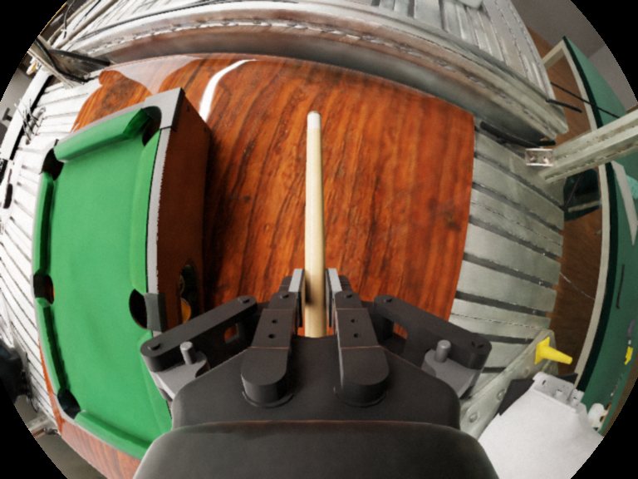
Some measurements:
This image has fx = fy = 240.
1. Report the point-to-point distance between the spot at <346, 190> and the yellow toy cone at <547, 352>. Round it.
32 cm
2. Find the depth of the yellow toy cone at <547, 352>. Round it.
17 cm
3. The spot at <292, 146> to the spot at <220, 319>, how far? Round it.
18 cm
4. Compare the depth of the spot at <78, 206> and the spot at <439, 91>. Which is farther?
The spot at <439, 91>
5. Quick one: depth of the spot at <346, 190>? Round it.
22 cm
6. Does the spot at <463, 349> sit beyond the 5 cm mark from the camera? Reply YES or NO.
YES
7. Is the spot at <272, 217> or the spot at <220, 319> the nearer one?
The spot at <220, 319>
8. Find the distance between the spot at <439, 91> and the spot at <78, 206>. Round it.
43 cm
